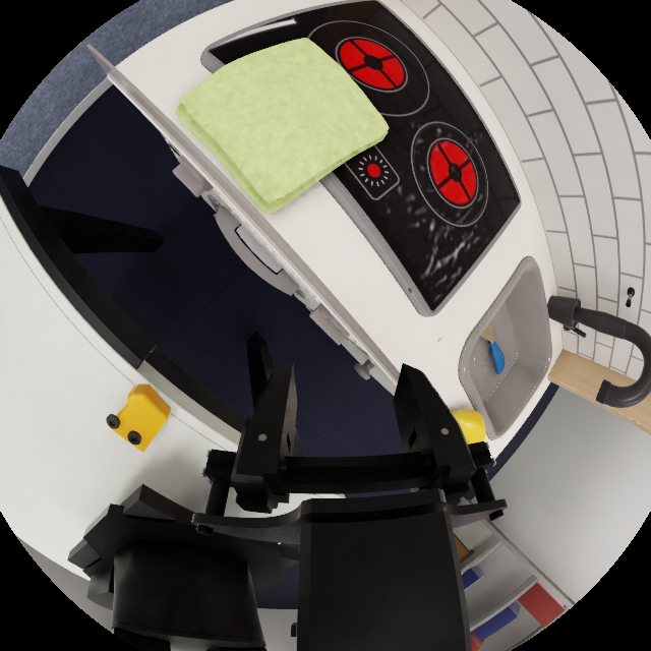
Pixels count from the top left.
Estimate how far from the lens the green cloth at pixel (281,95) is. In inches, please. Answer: 4.4 inches
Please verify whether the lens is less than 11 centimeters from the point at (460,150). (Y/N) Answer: N
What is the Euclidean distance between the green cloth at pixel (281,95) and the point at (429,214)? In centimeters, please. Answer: 13.8 centimeters
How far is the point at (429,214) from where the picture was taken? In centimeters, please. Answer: 17.8 centimeters
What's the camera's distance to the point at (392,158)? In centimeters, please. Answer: 15.7 centimeters
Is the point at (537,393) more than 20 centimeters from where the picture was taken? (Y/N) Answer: Y
